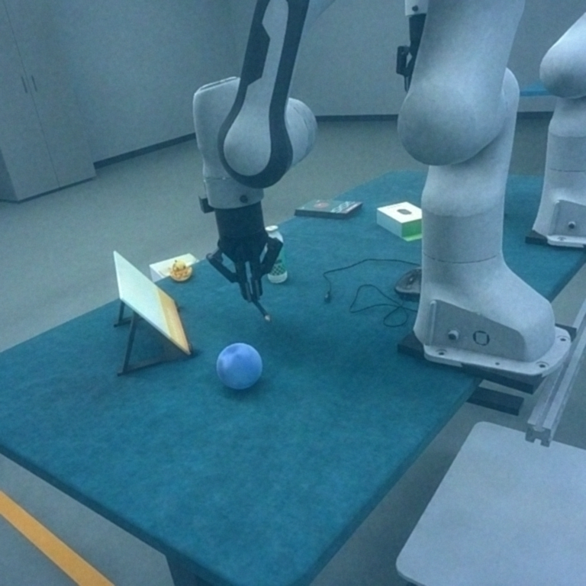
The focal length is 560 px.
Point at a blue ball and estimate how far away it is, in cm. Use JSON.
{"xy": [248, 365], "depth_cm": 78.1}
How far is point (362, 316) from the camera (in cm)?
97.1
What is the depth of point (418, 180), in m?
1.71
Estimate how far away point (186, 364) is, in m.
0.90
